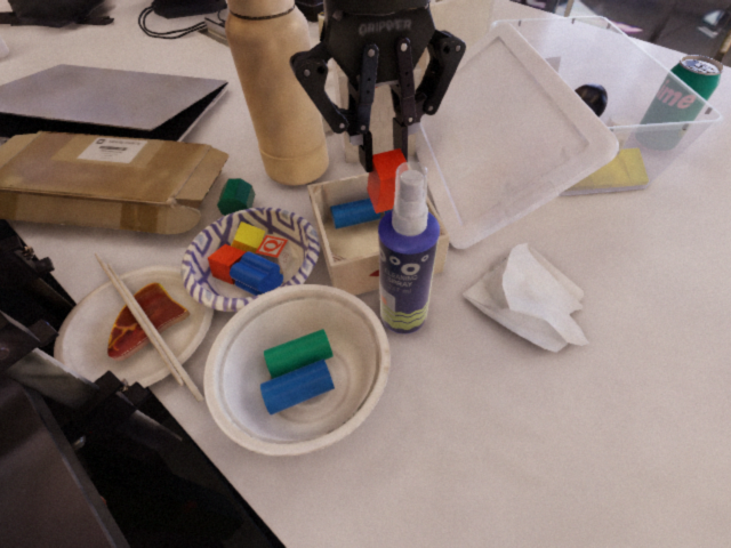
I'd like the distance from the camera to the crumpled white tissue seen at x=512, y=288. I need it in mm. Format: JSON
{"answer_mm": 391}
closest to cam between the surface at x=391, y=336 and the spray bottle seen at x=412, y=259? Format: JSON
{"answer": "spray bottle seen at x=412, y=259"}
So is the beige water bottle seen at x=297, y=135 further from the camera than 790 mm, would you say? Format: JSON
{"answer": false}
